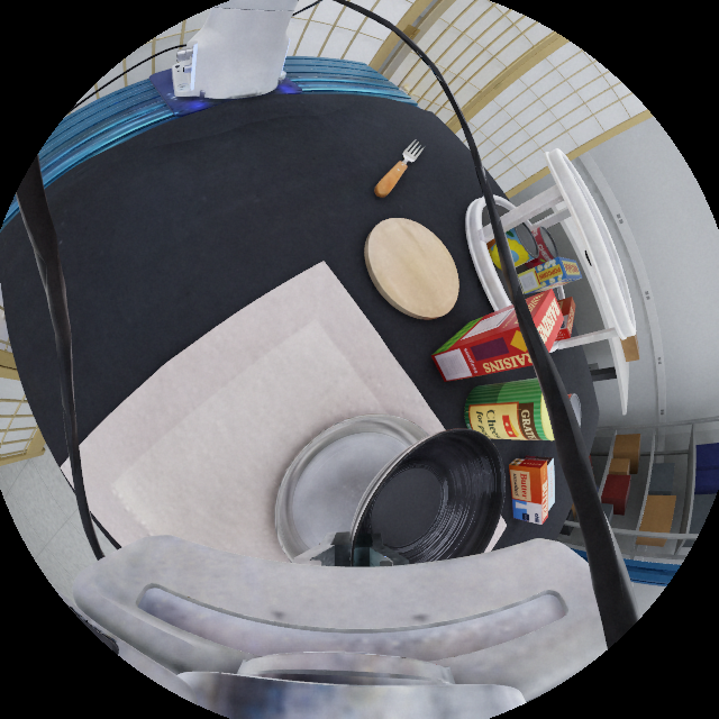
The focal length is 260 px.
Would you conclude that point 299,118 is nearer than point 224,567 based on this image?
No

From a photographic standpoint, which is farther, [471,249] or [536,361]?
[471,249]

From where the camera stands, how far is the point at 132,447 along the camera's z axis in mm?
139

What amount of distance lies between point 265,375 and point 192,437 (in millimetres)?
76

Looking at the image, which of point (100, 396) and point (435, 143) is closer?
point (100, 396)

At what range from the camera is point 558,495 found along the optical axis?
38.5cm

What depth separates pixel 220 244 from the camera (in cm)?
19.3

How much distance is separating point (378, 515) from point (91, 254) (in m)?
0.331

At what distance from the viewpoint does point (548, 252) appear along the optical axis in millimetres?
332

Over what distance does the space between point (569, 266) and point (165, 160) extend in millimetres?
562

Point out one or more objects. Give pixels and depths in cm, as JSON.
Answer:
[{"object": "round wooden coaster", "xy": [410, 283], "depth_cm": 26.2}, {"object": "fork", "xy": [385, 185], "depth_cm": 27.3}, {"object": "butter box", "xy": [536, 502], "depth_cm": 26.8}]

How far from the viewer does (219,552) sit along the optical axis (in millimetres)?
83

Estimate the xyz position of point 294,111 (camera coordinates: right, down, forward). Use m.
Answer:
(-0.092, -0.353, 0.249)

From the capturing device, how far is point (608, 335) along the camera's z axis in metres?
0.289

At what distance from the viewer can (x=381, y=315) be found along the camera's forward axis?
0.252 m

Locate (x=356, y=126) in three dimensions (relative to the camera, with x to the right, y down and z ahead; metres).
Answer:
(-0.004, -0.357, 0.292)

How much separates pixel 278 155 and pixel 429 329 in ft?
0.879

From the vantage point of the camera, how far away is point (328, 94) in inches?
11.12
